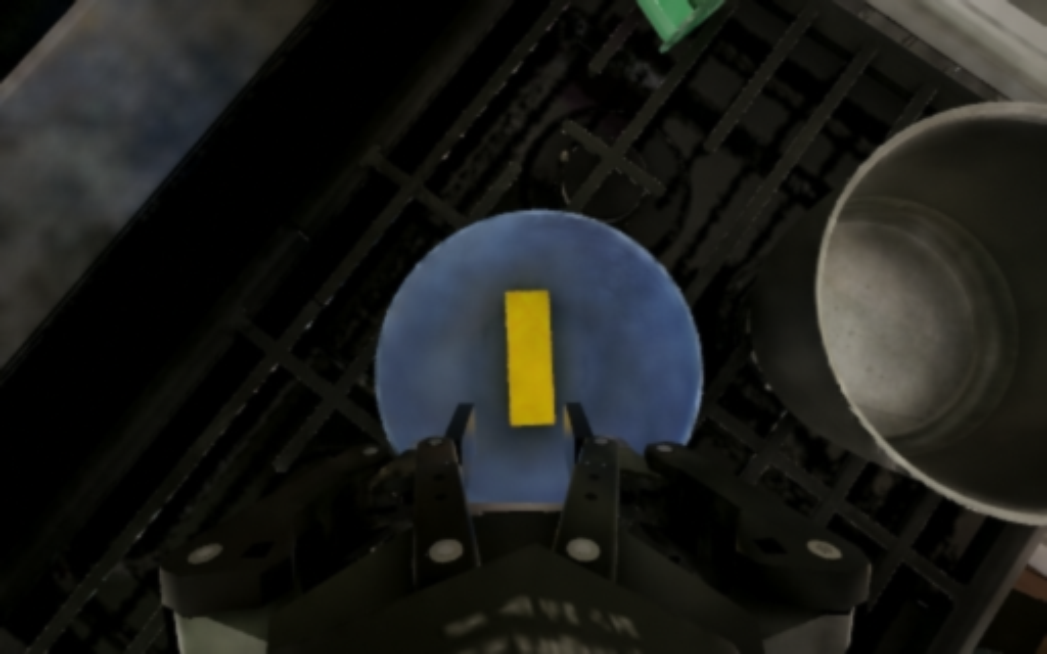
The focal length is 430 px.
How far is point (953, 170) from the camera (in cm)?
24.5
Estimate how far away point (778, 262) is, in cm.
24.3
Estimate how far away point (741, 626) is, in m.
0.07
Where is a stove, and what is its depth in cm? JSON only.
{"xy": [217, 336], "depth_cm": 29.2}
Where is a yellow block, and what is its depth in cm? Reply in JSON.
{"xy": [532, 370], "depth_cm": 25.6}
